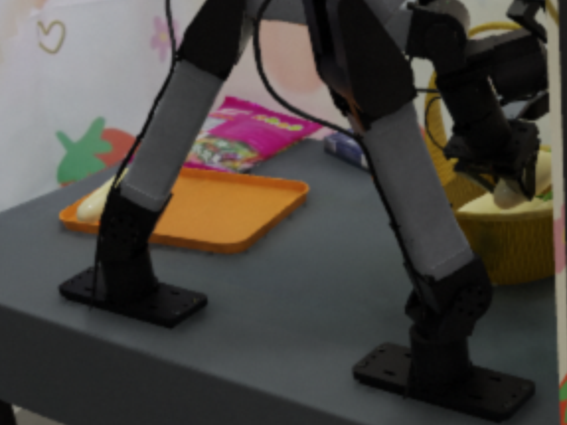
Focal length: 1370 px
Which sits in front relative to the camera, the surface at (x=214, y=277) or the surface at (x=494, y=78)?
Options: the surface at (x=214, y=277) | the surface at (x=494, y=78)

the surface at (x=494, y=78)

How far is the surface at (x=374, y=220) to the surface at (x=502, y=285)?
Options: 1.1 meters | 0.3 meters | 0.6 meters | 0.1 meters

0.3 meters

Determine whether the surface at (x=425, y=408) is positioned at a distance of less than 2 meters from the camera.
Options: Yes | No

Yes

